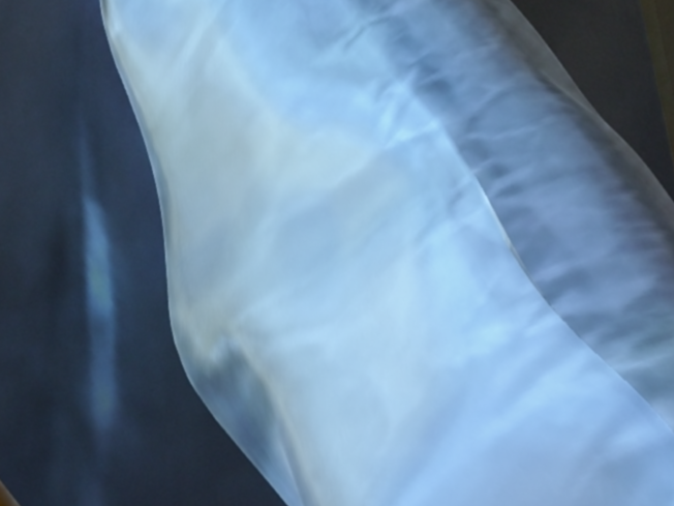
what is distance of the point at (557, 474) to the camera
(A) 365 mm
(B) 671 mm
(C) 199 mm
B

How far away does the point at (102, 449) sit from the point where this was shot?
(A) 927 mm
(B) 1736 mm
A

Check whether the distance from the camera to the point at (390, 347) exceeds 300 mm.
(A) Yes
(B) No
A

